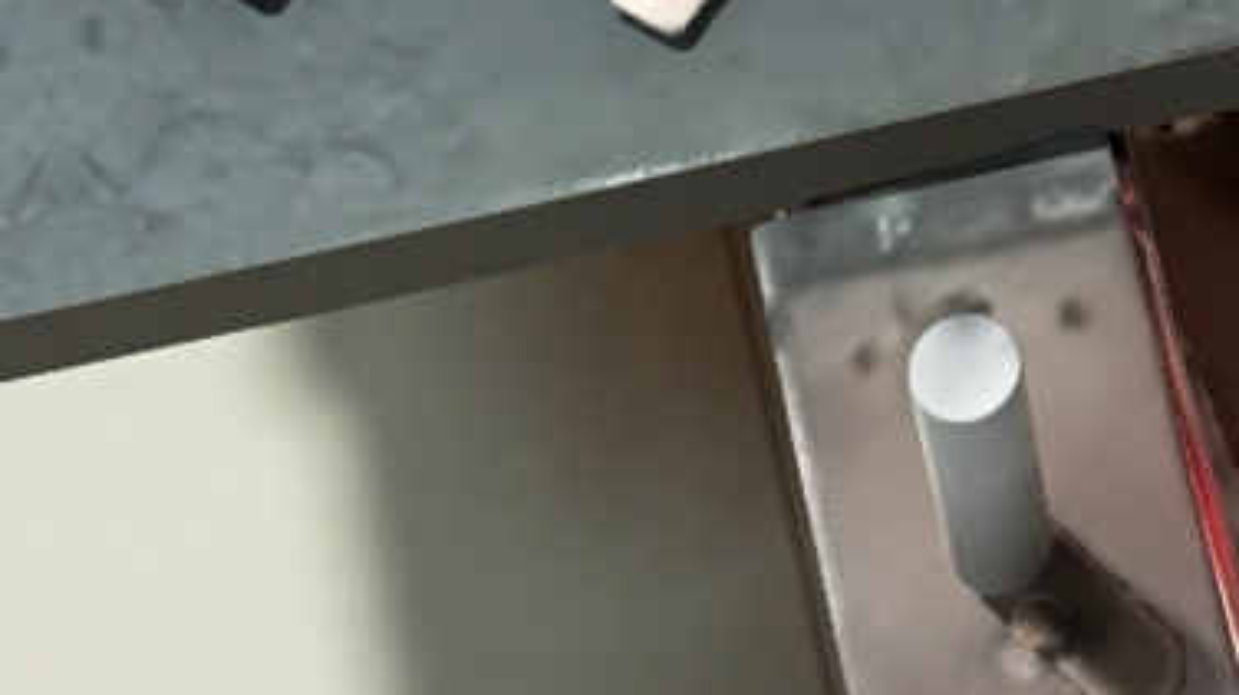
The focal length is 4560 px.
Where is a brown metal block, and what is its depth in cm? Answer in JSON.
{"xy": [1009, 443], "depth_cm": 54.7}
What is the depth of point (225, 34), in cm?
61.4
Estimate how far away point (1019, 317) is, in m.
0.607
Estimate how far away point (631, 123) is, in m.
0.606
